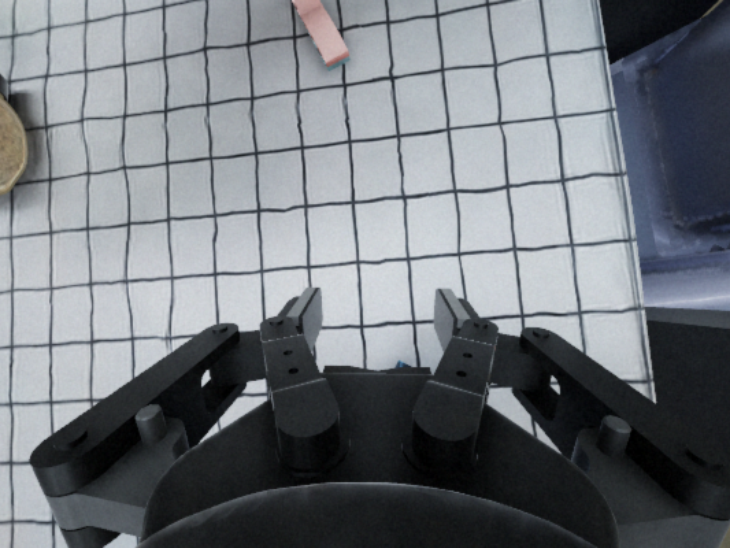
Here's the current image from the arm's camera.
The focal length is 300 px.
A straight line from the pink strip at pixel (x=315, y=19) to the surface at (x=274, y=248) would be 185 mm long.
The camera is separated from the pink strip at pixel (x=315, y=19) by 242 mm.
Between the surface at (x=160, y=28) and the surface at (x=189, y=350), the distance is 313 mm.
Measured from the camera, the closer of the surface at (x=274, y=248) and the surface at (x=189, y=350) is the surface at (x=189, y=350).
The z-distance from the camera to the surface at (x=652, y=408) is 69 mm.
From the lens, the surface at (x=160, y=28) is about 263 mm away.
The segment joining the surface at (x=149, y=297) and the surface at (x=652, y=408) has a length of 297 mm.
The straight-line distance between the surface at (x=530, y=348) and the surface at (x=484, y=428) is 44 mm.
